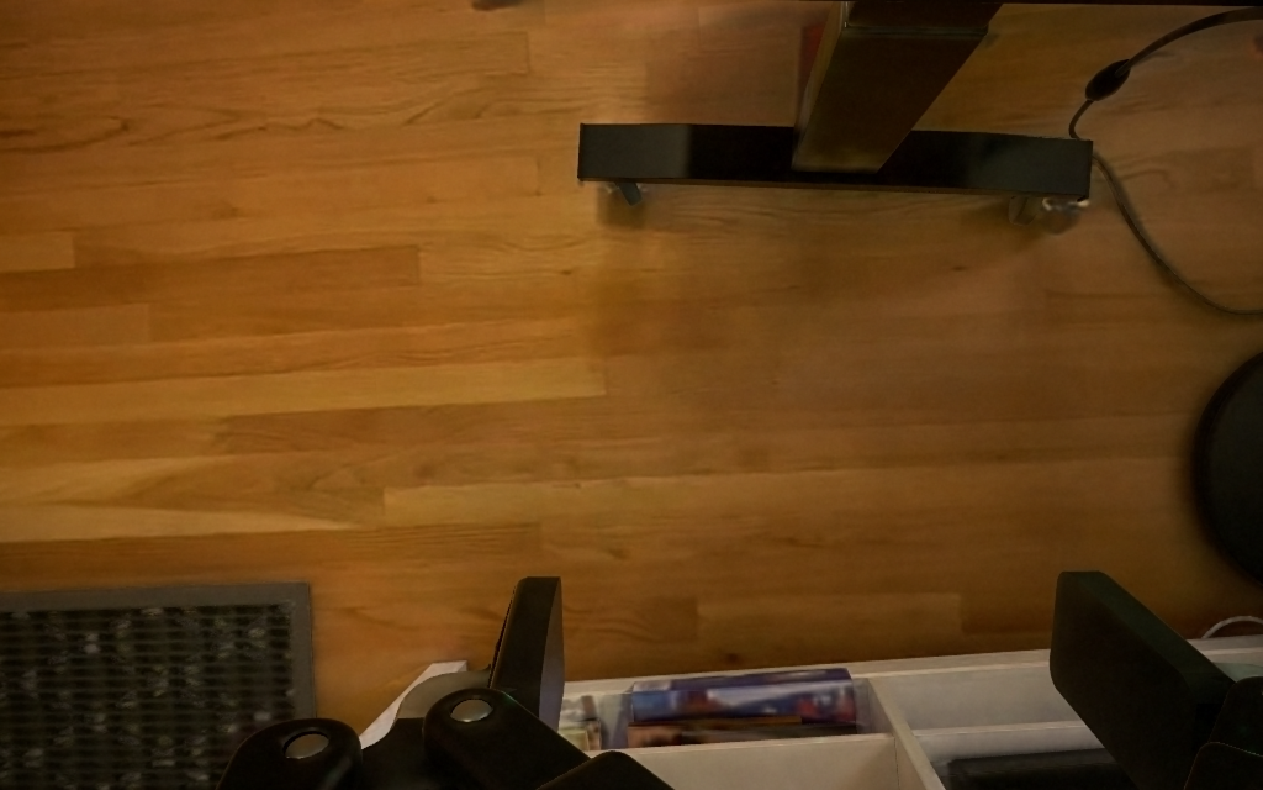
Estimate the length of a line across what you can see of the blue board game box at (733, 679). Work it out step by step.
Actual size ≈ 25.5 cm
Edges: (633, 686), (848, 672)
Apparent size = √((848 - 633)² + (686 - 672)²) = 215 px
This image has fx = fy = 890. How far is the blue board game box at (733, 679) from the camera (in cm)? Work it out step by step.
Depth = focal length · actual size / apparent size = 890 · 25.5 / 215 = 105.6 cm
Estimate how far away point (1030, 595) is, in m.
1.201
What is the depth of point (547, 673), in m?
0.129
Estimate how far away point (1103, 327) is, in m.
1.188
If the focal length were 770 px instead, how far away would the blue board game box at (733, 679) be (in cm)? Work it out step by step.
Depth = focal length · actual size / apparent size = 770 · 25.5 / 215 = 91.3 cm
